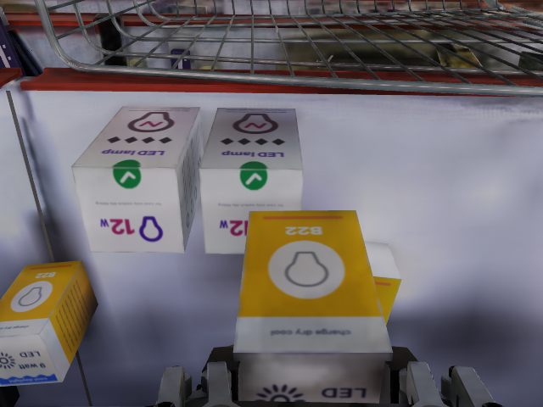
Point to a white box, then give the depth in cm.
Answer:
[144, 162], 30.3 cm

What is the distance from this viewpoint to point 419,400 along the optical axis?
0.398ft

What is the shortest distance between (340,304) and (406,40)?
0.362 metres

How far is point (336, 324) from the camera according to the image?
7.30 inches

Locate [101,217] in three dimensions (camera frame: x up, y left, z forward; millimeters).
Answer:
(-9, 112, 314)

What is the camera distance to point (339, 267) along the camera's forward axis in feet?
0.709

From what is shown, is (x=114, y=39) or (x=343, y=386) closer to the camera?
(x=343, y=386)

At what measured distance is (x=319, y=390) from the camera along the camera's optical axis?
0.184 m

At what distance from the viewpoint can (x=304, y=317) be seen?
0.189 meters

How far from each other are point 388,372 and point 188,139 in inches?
8.89

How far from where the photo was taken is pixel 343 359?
17.5cm

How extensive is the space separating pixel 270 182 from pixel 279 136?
0.055m

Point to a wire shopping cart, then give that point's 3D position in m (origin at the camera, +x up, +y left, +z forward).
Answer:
(372,85), at (0.087, -0.075, 0.351)

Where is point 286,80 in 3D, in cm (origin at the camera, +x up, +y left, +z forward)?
(9.3, -1.1, 36.2)

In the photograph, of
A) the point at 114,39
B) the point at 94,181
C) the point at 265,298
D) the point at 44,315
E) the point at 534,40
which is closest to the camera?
the point at 265,298

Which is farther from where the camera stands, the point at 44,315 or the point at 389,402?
the point at 44,315

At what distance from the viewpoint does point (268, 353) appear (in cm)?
17.4

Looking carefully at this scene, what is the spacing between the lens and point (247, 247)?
0.759ft

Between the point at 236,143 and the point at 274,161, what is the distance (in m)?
0.039
